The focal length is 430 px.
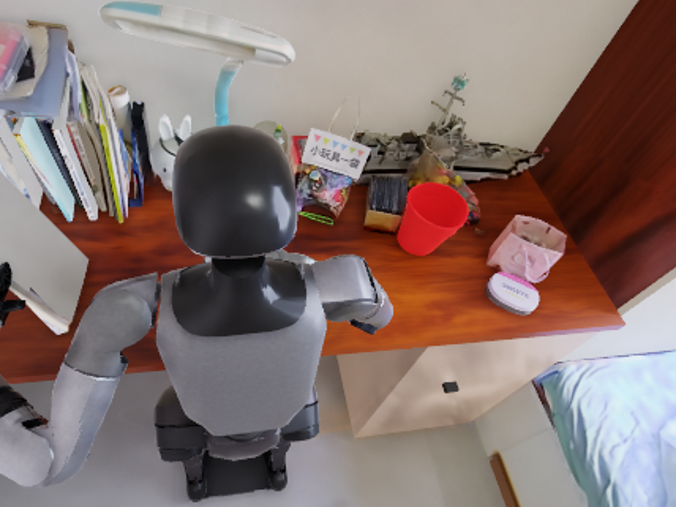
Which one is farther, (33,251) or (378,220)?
(378,220)

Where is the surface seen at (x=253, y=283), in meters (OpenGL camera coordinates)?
(-0.090, -0.033, -0.456)

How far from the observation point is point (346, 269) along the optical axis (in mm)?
554

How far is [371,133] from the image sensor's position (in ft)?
3.697

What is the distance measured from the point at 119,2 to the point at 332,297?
0.564m

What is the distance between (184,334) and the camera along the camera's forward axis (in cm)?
47.3

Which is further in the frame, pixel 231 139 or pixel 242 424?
pixel 242 424

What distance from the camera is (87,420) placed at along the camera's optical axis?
465 millimetres

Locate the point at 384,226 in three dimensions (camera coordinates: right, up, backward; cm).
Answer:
(11.2, 6.1, -106.6)

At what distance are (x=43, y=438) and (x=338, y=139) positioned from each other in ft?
2.660

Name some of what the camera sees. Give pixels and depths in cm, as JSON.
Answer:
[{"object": "grey rectangular slab", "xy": [57, 259], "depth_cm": 77.1}]

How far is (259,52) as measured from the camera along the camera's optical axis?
72.6 centimetres

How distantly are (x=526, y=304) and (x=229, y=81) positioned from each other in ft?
2.572

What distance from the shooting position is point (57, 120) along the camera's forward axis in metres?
0.779

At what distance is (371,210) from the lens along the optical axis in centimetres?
102.8

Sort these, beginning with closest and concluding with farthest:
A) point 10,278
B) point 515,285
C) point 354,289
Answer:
point 354,289
point 10,278
point 515,285

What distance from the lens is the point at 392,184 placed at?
108.4 centimetres

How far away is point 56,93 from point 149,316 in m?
0.505
